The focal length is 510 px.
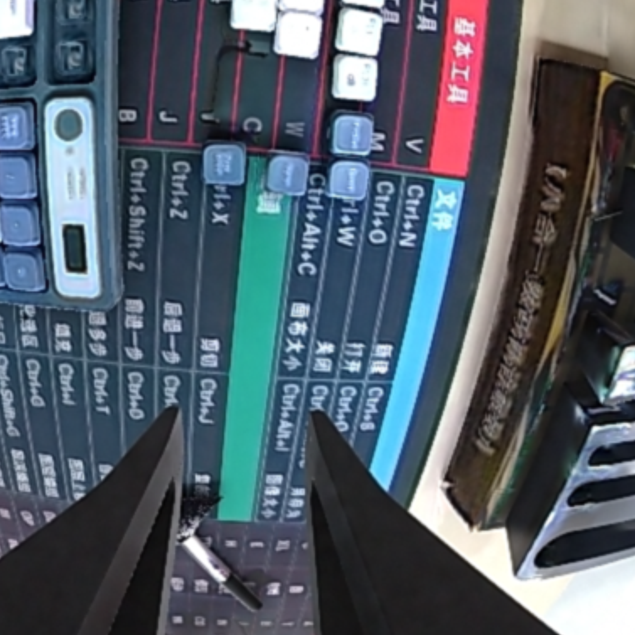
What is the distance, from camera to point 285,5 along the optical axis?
0.165m

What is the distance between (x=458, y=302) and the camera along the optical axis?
24.2cm

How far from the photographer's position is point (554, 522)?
0.210m

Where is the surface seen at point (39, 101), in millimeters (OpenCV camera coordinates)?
(-98, -75, 151)

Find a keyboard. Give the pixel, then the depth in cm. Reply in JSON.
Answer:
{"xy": [21, 197], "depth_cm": 16.3}

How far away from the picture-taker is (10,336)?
0.707ft

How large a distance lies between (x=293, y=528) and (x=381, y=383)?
110mm

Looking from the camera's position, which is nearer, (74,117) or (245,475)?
(74,117)

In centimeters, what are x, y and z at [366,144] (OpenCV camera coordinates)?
(2.0, -6.7, 19.2)

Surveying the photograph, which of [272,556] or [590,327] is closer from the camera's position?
[590,327]

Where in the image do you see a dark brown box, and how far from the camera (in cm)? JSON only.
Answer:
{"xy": [586, 130], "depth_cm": 17.9}

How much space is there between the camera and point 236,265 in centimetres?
21.7

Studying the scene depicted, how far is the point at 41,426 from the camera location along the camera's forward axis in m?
0.239

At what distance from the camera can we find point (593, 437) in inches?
7.46

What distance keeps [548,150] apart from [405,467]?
0.182 m

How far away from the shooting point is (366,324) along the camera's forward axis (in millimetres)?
239

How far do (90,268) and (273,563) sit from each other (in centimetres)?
22.5

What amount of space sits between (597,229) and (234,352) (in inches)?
6.69

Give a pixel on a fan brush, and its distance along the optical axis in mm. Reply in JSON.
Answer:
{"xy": [245, 595], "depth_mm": 301}
